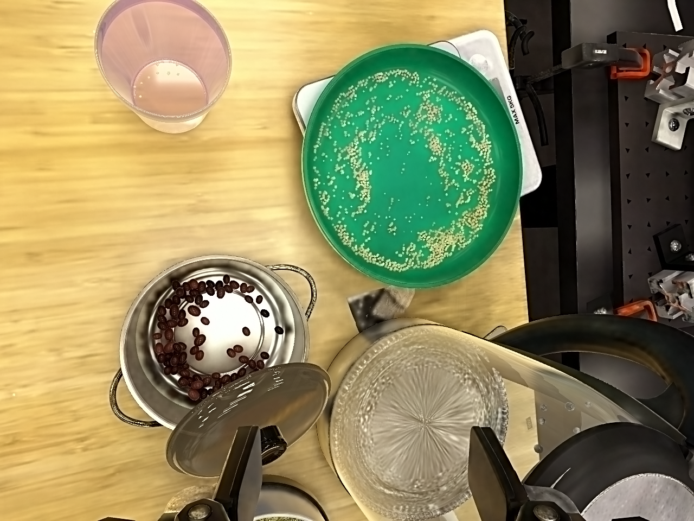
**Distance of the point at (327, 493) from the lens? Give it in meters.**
0.402 m

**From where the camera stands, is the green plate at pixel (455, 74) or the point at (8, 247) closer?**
The point at (8, 247)

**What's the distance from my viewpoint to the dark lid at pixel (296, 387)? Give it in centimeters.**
31.5 cm

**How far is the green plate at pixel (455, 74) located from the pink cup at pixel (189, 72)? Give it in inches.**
8.1 in

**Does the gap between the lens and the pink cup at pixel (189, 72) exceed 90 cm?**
No

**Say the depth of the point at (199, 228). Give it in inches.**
14.4 in

